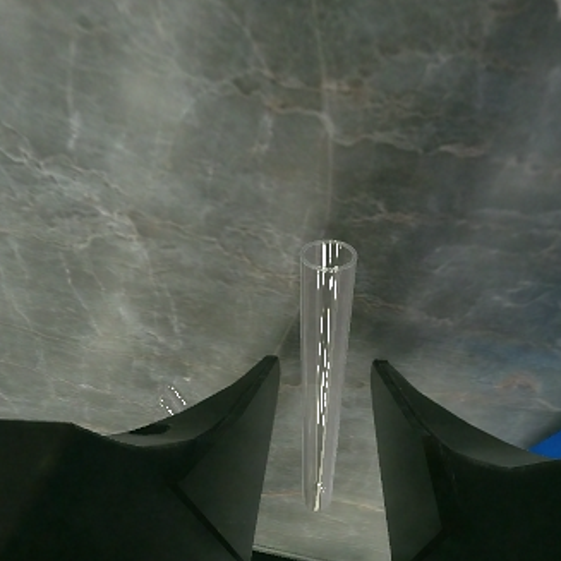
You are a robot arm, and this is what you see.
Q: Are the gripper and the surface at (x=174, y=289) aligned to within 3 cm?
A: Nope
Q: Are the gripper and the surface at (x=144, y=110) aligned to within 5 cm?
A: Nope
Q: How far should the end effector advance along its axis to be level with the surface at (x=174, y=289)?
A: 1.1 cm or so.
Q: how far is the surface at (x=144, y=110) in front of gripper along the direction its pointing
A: The surface at (x=144, y=110) is 2.0 cm ahead.
